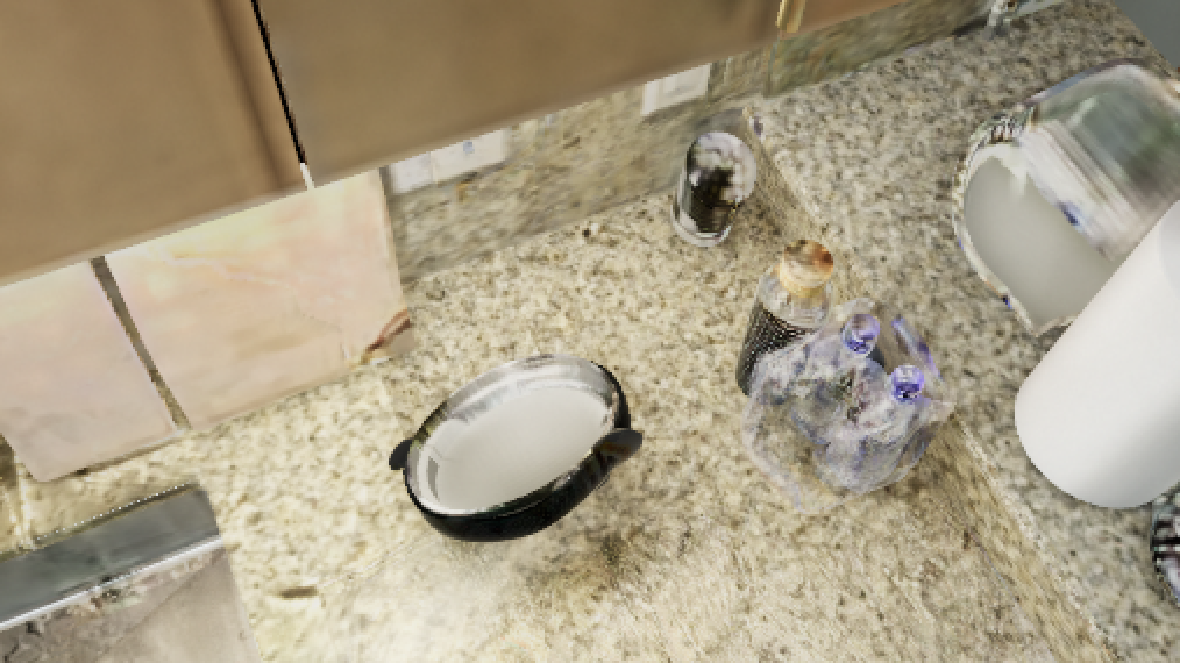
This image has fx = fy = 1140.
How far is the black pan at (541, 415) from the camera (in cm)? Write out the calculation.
Actual span ≈ 21.4 cm
Edges: (420, 514), (618, 381)
Apparent span = √((618 - 420)² + (514 - 381)²) = 239 px
Depth = focal length × actual span / apparent span = 1140 × 21.4 / 239 = 102.1 cm
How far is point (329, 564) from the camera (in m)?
1.08
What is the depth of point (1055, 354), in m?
0.98
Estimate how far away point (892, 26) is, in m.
1.22
